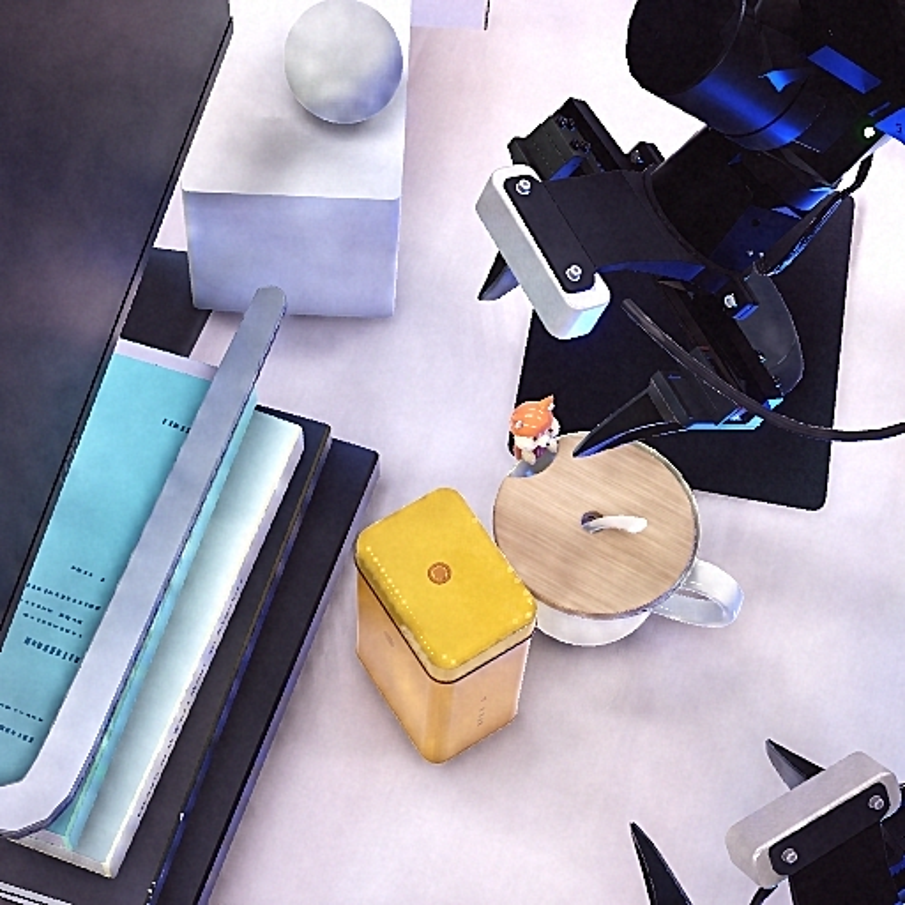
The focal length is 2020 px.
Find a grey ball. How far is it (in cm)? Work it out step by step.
Pixel: (354, 38)
Endpoints: (282, 61), (402, 61)
Apparent span = 402 - 282 = 120 px
Actual span ≈ 6.3 cm
Depth = focal length · actual span / apparent span = 2020 · 6.3 / 120 = 106.0 cm
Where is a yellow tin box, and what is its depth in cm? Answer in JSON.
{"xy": [425, 711], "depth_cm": 98.0}
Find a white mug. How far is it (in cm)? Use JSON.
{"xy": [723, 587], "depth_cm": 101.2}
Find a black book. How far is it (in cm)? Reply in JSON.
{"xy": [172, 806], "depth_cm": 96.6}
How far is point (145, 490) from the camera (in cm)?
99.4
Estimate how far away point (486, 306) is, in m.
1.163
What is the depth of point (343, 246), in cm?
109.1
